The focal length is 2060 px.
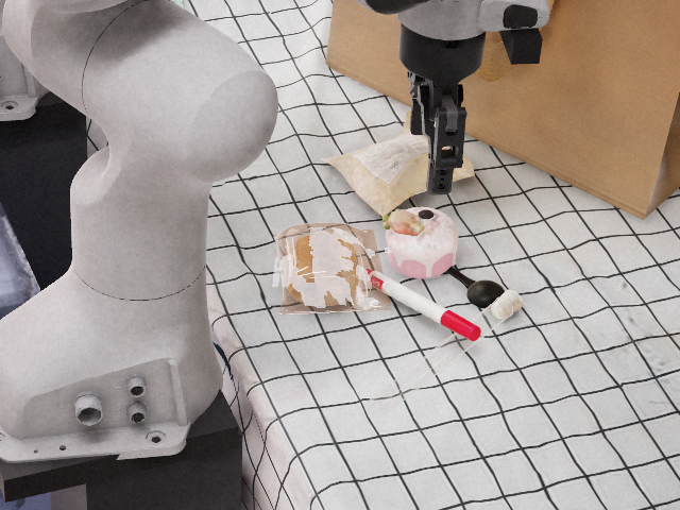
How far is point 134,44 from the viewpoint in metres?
1.519

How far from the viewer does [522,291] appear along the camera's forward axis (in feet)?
6.367

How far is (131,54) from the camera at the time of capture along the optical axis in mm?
1516

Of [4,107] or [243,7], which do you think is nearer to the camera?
[4,107]

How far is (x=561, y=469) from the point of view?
176.1 cm

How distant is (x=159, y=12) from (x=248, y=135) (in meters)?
0.120

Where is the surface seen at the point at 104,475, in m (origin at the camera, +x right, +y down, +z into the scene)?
(-0.197, 0.185, 1.724)

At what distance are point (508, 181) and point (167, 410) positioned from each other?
50.9cm

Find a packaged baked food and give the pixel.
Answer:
(338, 256)

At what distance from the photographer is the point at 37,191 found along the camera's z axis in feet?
7.133

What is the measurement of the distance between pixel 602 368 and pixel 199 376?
1.240 ft

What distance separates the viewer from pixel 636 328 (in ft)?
6.241

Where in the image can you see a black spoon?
(487, 292)

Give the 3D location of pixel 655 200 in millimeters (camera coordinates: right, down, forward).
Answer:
(312, -54, 2039)

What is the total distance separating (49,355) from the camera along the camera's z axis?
168.9 cm

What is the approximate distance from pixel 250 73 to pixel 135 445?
0.376m

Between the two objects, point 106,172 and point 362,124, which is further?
point 362,124

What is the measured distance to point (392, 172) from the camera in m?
2.022

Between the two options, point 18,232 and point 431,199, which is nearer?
point 431,199

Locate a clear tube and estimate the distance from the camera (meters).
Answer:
[422, 376], 1.818 meters
